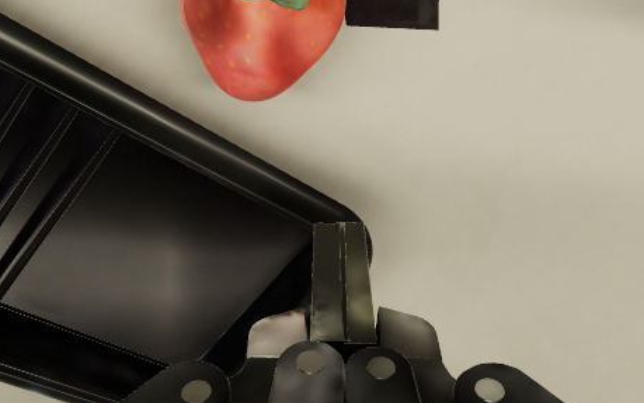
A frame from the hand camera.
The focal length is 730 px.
1. Which of these two is further from the camera: the surface at 233,173, the surface at 484,240?
surface at 484,240
2. The red toy fruit located at 279,0 is how far from the camera? Use inches. Just the number.
8.4
3. What depth would a depth sensor at the camera report for the surface at 56,229? Use inches. Just the number.
11.9
4. please estimate depth for the surface at 417,13
Use inches. Just the number.
10.6
5. What distance separates the surface at 232,233 from the camera? Use inches. Just the number.
12.5
6. depth from camera for the surface at 487,340
Use inches. Just the number.
15.4
7. Camera distance of the surface at 227,65? Use inches. Just the number.
9.1
8. need distance the surface at 233,173 to the red toy fruit located at 279,0
Use inches. Just the number.
2.9
